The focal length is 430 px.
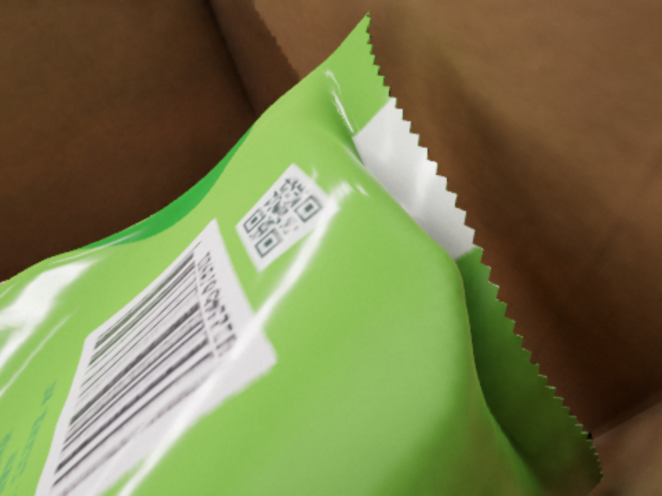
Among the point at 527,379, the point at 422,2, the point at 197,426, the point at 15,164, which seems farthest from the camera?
the point at 15,164

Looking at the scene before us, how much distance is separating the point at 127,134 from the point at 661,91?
18.5 centimetres

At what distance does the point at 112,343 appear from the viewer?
0.060 metres

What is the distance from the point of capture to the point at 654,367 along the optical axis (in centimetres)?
10.3

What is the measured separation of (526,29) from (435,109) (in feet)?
0.108

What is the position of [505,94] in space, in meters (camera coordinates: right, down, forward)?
(0.035, -0.031, 0.086)

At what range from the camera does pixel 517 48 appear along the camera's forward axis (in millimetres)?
77

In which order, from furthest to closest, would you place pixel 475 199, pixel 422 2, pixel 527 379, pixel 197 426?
pixel 475 199
pixel 422 2
pixel 527 379
pixel 197 426

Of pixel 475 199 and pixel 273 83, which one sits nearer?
pixel 475 199

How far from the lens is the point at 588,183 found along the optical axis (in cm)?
8.4

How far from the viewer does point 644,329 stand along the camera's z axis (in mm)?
97

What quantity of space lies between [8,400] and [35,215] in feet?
0.472

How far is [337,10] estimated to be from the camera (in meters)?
0.111

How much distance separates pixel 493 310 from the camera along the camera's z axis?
2.50 inches

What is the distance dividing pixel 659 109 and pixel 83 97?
7.12 inches

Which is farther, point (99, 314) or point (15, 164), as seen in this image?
point (15, 164)

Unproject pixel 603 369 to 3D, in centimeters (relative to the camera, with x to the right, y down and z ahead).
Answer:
(7.5, 3.4, 11.9)

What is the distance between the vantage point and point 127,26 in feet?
0.528

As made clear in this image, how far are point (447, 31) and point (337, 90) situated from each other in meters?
0.025

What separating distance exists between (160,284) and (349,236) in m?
0.033

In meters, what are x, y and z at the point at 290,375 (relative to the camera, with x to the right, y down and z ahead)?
(-0.004, 0.012, 0.042)

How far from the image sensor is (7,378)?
0.067m
